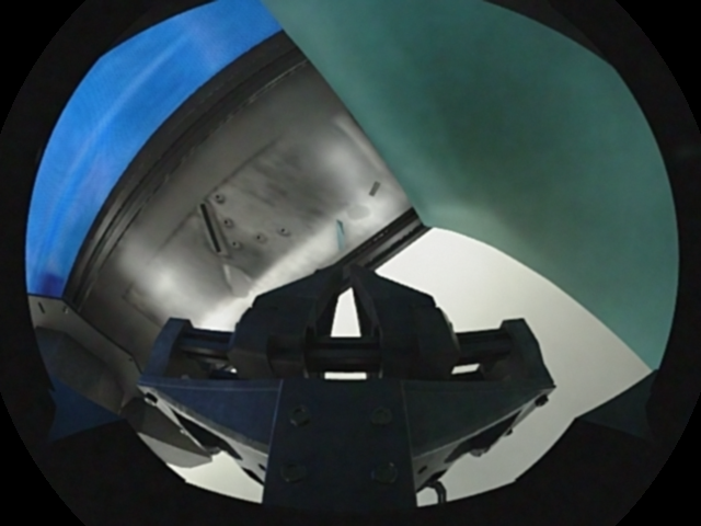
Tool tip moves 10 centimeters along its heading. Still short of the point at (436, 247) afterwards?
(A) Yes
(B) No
(A) Yes
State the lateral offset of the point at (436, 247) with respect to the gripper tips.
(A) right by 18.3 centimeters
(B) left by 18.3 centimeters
(A) right by 18.3 centimeters
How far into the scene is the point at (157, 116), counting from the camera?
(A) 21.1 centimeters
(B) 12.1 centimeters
(B) 12.1 centimeters
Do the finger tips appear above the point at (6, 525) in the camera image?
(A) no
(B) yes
(B) yes
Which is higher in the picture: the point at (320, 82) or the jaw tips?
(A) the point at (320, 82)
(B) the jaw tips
(A) the point at (320, 82)
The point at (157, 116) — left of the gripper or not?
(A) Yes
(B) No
(A) Yes
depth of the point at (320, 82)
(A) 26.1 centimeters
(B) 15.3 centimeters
(B) 15.3 centimeters
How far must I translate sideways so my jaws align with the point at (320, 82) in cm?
left by 1.9 centimeters
